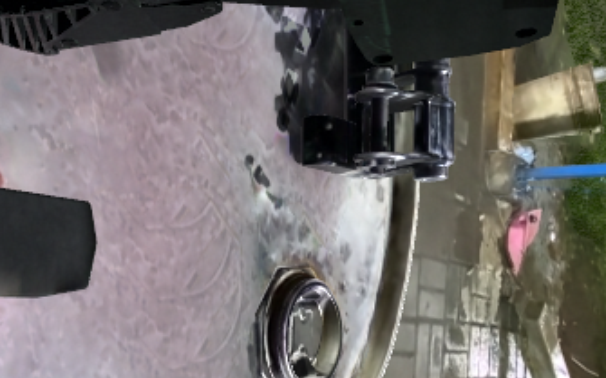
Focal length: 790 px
What's the depth to the spot at pixel column 523, row 8?
[1] 0.186 m [2] 0.584 m [3] 0.330 m [4] 1.033 m
[1]

Could you estimate how far the drum bung flange at column 268, row 351 is from the camera?
[1] 0.095 m [2] 0.199 m [3] 0.864 m [4] 0.414 m
[4]

The engine mount bracket at column 373, row 122 — depth?
[1] 0.916 m [2] 0.440 m
[2]

From the camera, how far is the spot at pixel column 80, row 257?
[1] 2.243 m [2] 1.024 m [3] 0.214 m [4] 0.468 m
[3]

